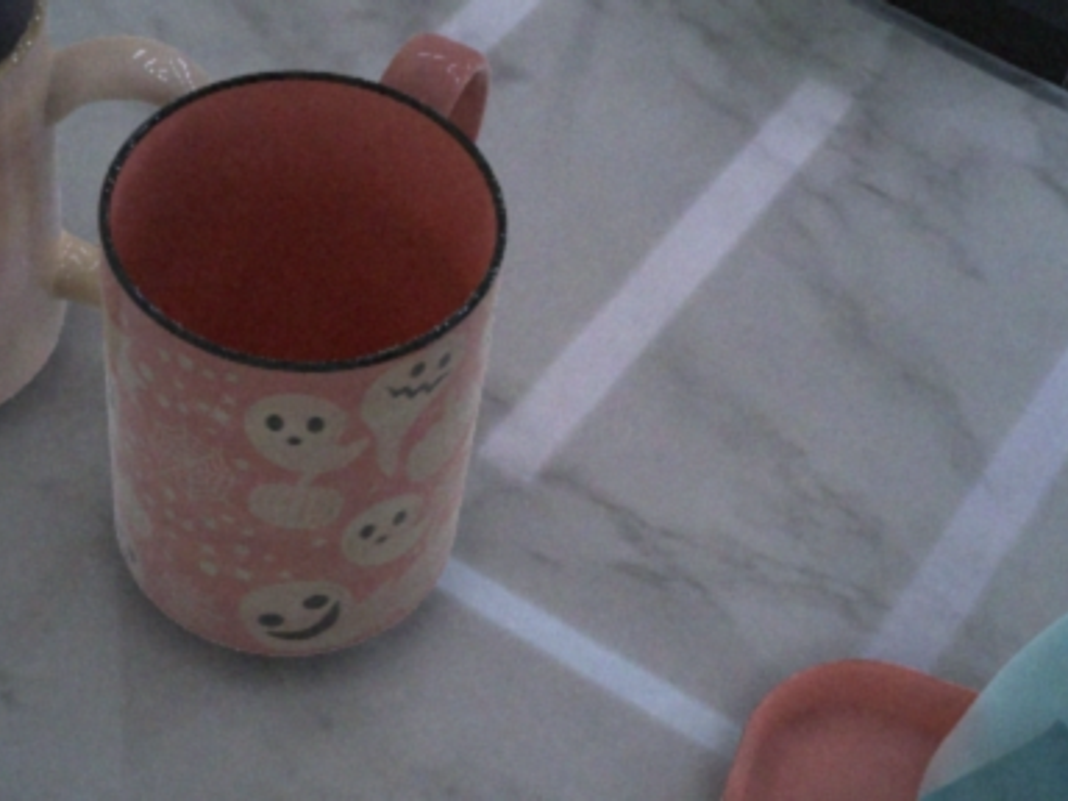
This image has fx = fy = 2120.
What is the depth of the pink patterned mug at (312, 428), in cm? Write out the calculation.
Real size ≈ 13.9 cm
Edges: (292, 70), (325, 653)
Size in the image = √((325 - 292)² + (653 - 70)²) = 584 px
Distance = focal length × real size / size in the image = 2120 × 13.9 / 584 = 50.5 cm
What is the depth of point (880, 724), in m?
0.530
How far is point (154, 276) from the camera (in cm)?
50.1
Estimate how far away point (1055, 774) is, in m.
0.418
